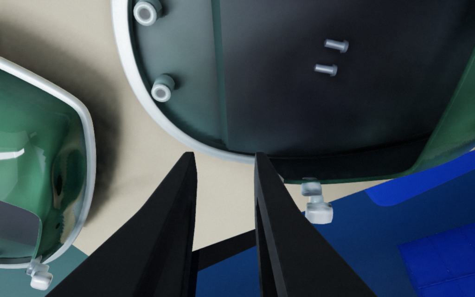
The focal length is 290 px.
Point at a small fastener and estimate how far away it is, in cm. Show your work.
Location: (337, 45)
Edge pixels: (324, 44), (348, 46)
Apparent span = √((348 - 324)² + (46 - 44)²) = 24 px
Physical span ≈ 1.0 cm
Depth = focal length × physical span / apparent span = 290 × 1.0 / 24 = 12.1 cm
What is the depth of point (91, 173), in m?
0.177
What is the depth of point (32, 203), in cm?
14.6
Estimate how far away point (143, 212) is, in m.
0.067
